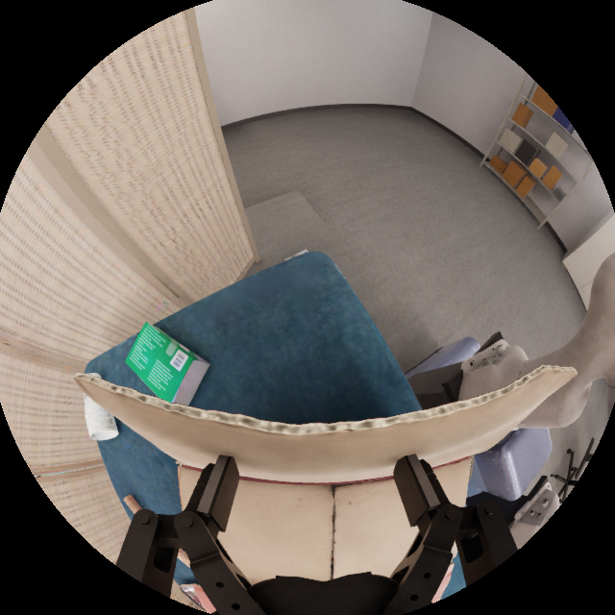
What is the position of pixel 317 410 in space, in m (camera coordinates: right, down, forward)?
(0.017, 0.174, 0.345)

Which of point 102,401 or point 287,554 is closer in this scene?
point 102,401

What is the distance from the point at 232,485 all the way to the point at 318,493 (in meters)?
0.133

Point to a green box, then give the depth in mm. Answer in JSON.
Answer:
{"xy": [168, 358], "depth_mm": 329}

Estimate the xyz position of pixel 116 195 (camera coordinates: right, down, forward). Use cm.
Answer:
(-48.8, -28.6, 36.5)

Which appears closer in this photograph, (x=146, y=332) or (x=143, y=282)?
(x=146, y=332)

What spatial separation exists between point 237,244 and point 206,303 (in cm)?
71.1

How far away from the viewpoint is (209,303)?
0.418 metres

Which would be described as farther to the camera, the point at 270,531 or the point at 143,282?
the point at 143,282

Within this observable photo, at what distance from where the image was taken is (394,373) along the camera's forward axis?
0.367 meters

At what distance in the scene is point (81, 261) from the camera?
35.9cm

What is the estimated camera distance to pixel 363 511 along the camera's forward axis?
15.0 cm

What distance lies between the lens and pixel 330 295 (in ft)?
1.392

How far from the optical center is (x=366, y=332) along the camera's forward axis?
1.300 feet

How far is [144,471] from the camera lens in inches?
10.97

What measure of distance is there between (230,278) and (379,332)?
92.5cm

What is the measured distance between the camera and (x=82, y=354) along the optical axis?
0.494 metres

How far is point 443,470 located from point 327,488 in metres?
0.130
